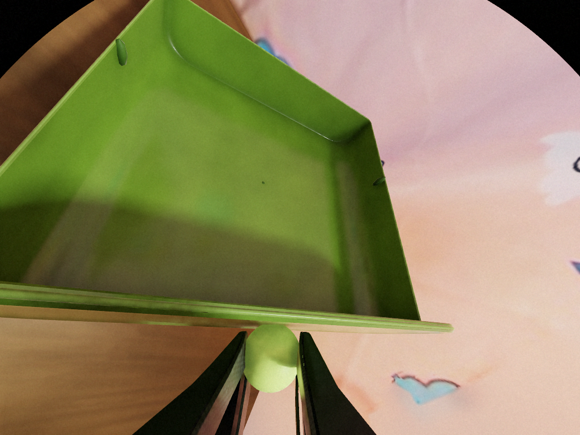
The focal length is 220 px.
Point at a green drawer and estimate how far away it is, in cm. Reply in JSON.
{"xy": [153, 152], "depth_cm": 13.1}
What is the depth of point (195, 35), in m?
0.164
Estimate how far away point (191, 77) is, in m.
0.172
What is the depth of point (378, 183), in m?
0.191
